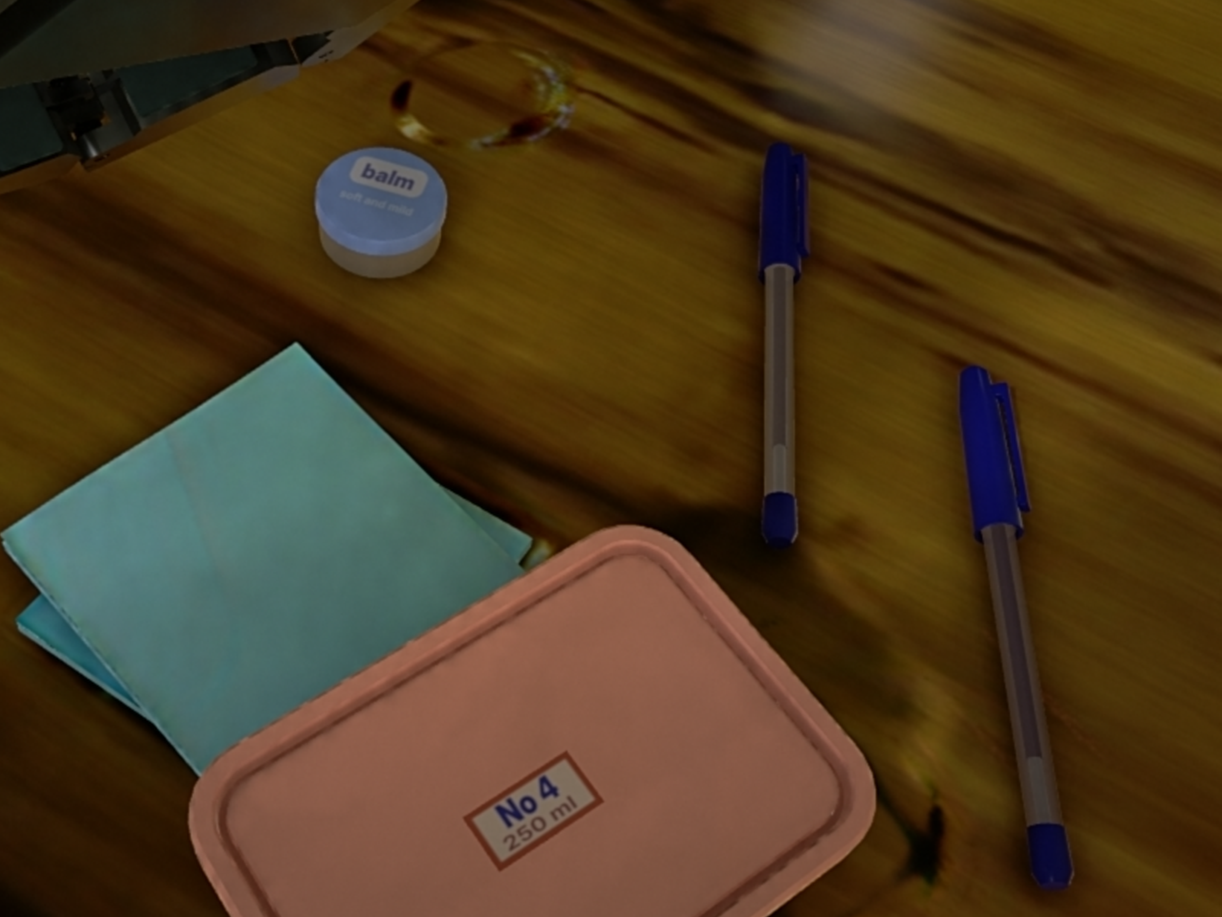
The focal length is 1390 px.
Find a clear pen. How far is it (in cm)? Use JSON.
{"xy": [1051, 846], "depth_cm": 31.3}
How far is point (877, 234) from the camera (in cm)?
42.9
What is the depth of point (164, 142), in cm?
43.4
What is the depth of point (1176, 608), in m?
0.361
